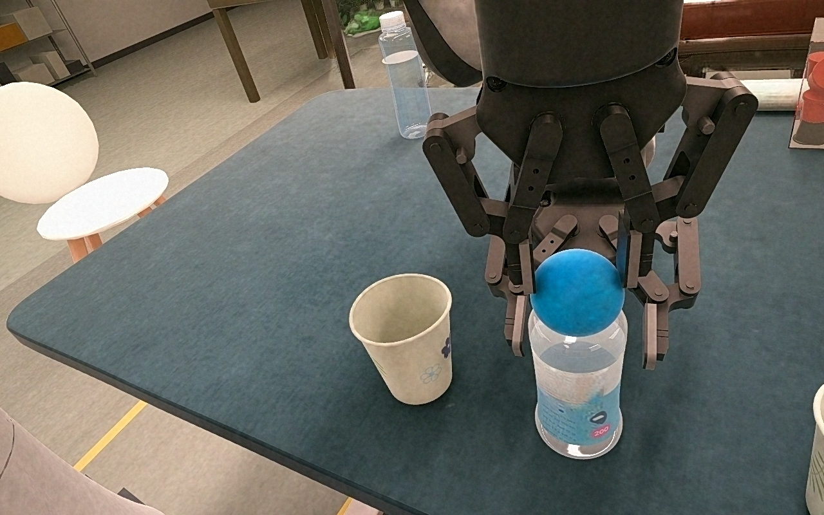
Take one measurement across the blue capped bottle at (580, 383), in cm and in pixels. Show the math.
Real size ~ 5.0 cm
Edges: (536, 383), (620, 384)
Apparent size = sqrt((620 - 536)**2 + (384 - 383)**2) = 84 px
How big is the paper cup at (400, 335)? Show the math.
Real size ~ 10.0 cm
Edges: (400, 274), (400, 401)
Apparent size = 401 - 274 = 127 px
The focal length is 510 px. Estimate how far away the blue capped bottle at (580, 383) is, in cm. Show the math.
Distance from the camera = focal length * real size / apparent size = 510 * 5.0 / 84 = 30.4 cm
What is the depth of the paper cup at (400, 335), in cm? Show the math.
Distance from the camera = focal length * real size / apparent size = 510 * 10.0 / 127 = 40.2 cm
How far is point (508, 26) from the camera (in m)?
0.178
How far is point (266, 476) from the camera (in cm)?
125.4
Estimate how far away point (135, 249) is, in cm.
70.8
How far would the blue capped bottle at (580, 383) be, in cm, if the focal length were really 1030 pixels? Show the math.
Distance from the camera = focal length * real size / apparent size = 1030 * 5.0 / 84 = 61.3 cm
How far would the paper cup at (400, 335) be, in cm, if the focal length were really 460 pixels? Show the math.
Distance from the camera = focal length * real size / apparent size = 460 * 10.0 / 127 = 36.2 cm
